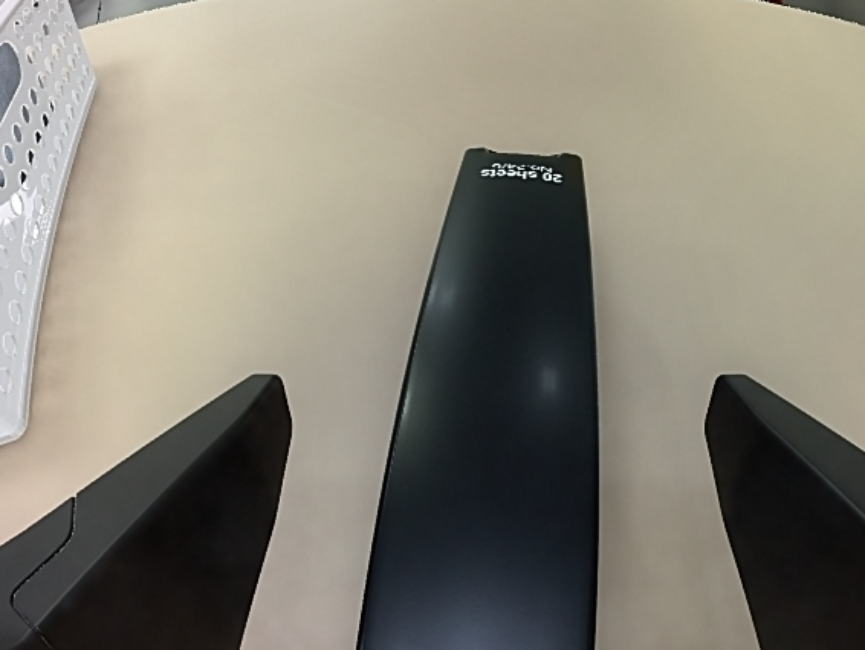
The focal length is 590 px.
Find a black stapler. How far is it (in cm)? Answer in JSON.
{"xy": [453, 502], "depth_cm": 6.8}
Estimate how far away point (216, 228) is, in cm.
16.4
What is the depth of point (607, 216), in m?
0.164
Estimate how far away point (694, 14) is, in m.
0.235
